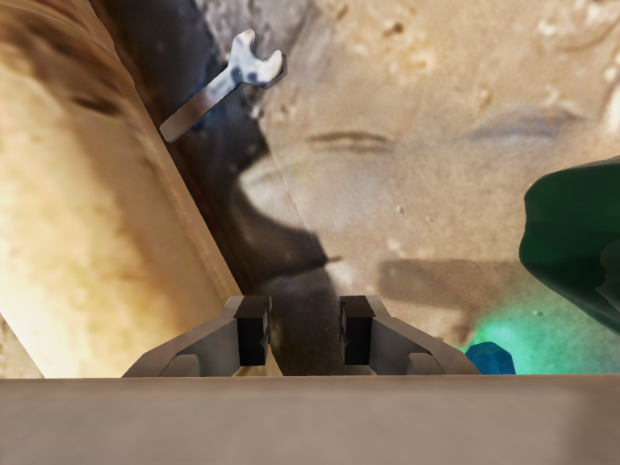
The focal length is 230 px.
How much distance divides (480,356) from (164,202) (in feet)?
0.847

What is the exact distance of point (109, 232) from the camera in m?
0.105

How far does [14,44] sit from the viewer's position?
9.6cm

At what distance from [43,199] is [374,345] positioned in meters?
0.141

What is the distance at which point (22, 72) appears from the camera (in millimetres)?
96

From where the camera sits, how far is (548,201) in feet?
0.510

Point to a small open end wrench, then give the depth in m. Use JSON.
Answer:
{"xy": [214, 94], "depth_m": 0.174}

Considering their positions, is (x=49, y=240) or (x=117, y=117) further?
(x=117, y=117)

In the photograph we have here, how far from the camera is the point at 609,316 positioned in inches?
5.75

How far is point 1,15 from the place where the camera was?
9.5cm

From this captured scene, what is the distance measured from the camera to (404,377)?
4.0 centimetres

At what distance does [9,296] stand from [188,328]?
0.071 m

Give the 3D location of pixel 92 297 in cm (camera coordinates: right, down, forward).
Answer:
(-9.5, 2.8, 10.0)

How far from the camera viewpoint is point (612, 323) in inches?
5.98

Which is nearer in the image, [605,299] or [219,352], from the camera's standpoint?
[219,352]

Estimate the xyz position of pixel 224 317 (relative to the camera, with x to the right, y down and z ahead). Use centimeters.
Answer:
(-2.7, 2.7, 7.2)

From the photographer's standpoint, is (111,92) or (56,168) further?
(111,92)

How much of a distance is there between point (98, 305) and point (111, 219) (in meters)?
0.039
